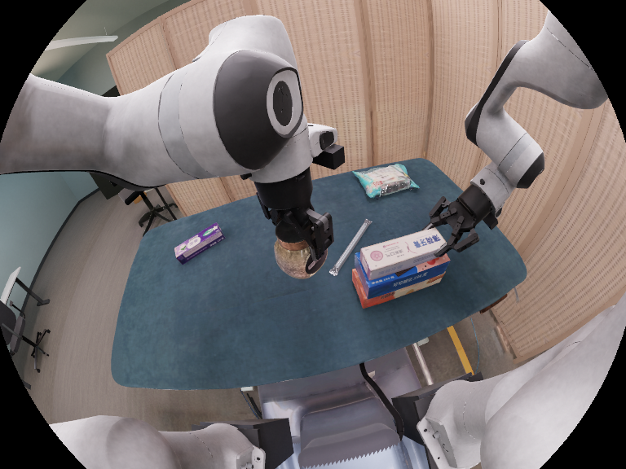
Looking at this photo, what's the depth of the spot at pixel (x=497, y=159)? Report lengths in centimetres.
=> 29 centimeters
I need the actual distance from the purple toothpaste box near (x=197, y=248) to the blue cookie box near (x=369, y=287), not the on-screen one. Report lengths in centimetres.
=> 57 centimeters
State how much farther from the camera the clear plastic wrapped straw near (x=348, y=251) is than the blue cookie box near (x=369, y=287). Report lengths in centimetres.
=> 19 centimeters
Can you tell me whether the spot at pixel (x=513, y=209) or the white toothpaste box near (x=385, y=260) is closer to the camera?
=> The white toothpaste box near (x=385, y=260)
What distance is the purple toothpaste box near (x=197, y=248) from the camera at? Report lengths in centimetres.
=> 70 centimeters
